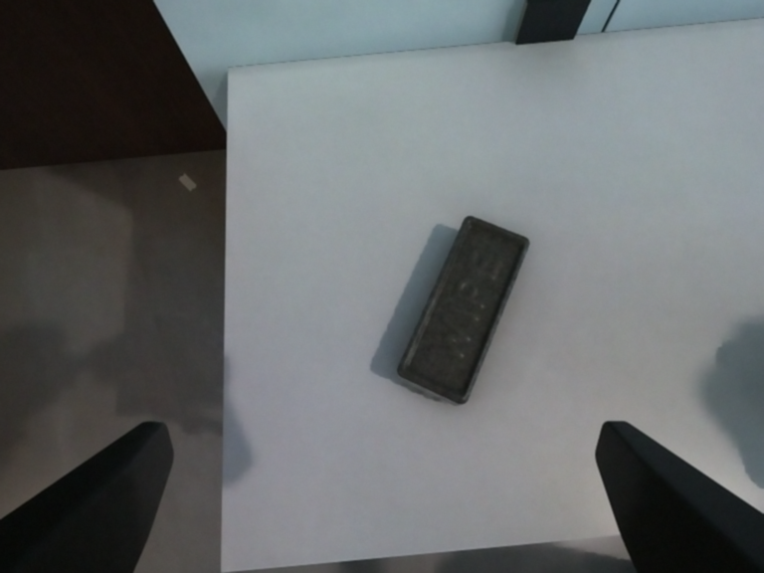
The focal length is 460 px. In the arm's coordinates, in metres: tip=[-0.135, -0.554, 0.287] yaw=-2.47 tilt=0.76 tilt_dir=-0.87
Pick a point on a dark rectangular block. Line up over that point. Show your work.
Dark rectangular block: pixel (442, 365)
Where the gripper would land: (392, 435)
Gap right in the picture: about 0.033 m
Gap up in the picture: about 0.043 m
Picture right, in the arm's axes = (cos(yaw), sin(yaw)) = (cos(-2.47), sin(-2.47)) = (-0.783, -0.622)
Picture up, in the arm's axes = (-sin(yaw), cos(yaw)) = (0.622, -0.783)
Move = gap right * picture right + gap up * picture up = 0.033 * (-0.783, -0.622) + 0.043 * (0.622, -0.783) = (0.001, -0.054) m
Goal = tip + move = (-0.135, -0.554) + (0.001, -0.054) = (-0.134, -0.608) m
Distance to move = sqrt(0.001^2 + (-0.054)^2) = 0.054 m
Lined up before moving (within 0.02 m)? 0.054 >= 0.02, so no
